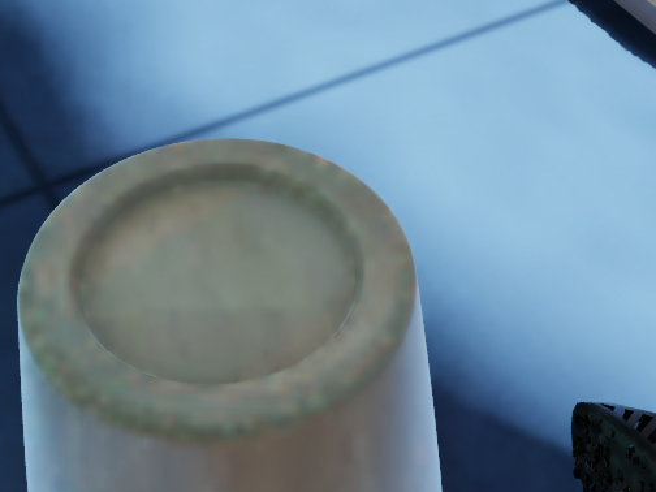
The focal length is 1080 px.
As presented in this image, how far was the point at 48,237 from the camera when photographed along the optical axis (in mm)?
140

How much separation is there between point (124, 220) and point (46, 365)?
0.085 ft

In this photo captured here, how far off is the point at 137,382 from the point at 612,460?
2.42 inches

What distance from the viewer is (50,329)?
13.0 centimetres

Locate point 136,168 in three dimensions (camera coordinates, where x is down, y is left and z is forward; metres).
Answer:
(-0.011, 0.027, 0.149)

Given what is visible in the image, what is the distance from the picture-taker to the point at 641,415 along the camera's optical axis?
141 mm

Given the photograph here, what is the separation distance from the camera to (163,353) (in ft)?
0.430

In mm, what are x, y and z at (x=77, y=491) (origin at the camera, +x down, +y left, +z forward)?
(31, 32, 136)

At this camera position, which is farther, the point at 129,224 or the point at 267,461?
the point at 129,224

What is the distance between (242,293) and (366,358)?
19mm

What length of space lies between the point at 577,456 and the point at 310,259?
0.153ft

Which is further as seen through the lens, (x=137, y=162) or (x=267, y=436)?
(x=137, y=162)

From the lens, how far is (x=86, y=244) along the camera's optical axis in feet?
0.464

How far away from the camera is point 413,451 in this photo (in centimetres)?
14.7

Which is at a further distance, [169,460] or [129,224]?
[129,224]

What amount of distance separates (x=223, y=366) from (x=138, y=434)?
0.044 feet

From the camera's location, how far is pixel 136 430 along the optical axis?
0.402 feet

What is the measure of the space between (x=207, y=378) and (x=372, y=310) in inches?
0.86

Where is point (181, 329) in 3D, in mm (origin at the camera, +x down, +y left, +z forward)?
(10, 18, 134)

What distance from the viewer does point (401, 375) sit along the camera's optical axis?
0.135 meters

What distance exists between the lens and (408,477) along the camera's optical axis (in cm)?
14.8
